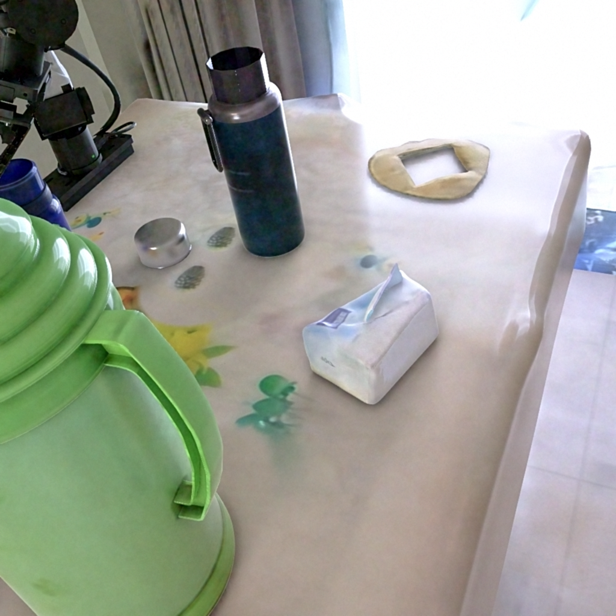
* **the dark teal bottle at (248, 106) z distance from camera:** 28.2 in.
* **the silver bottle cap at (150, 239) distance from viewpoint:** 33.8 in.
* **the white tissue pack at (360, 358) distance to camera:** 24.2 in.
* **measured depth of the spot at (231, 362):** 28.4 in.
* **the spot at (357, 595)/the spot at (93, 585) closer to camera:** The spot at (93, 585).
* **estimated depth of the spot at (82, 138):** 39.8 in.
* **the spot at (397, 284) camera range:** 26.6 in.
